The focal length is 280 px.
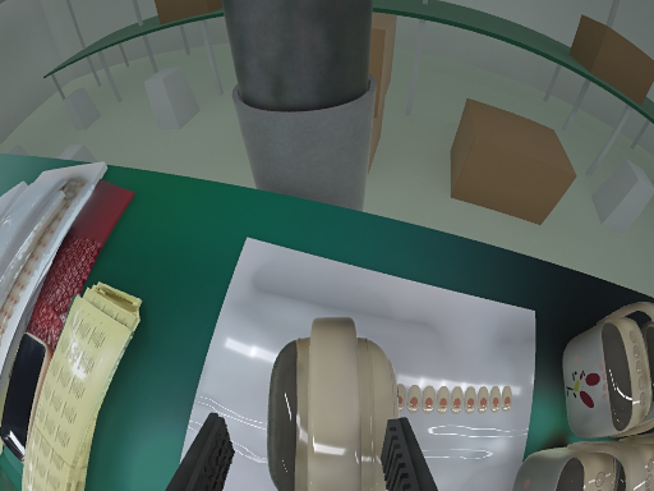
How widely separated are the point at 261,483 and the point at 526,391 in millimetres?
242

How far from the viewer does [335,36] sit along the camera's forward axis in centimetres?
20.4

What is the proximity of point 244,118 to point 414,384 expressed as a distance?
0.31 meters

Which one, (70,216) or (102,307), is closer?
(102,307)

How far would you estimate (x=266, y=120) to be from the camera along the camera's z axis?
26.7cm

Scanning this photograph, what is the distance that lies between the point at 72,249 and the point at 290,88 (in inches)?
14.37

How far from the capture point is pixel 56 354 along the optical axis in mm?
177

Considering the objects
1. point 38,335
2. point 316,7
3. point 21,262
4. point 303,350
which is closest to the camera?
point 303,350

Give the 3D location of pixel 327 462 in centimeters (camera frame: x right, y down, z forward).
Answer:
(0.0, 7.9, 8.2)

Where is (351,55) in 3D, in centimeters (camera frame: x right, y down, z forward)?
(2.4, -18.4, 22.9)

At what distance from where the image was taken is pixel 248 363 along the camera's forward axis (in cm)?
21.7

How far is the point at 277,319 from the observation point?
0.24 m

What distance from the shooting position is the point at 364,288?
10.05 inches

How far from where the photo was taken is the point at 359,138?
1.029 ft

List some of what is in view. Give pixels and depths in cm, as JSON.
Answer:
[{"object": "red plastic packaging", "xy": [72, 280], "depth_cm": 25.7}]

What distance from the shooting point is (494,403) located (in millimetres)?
185

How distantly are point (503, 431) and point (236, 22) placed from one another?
1.431ft

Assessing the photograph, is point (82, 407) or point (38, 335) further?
point (38, 335)
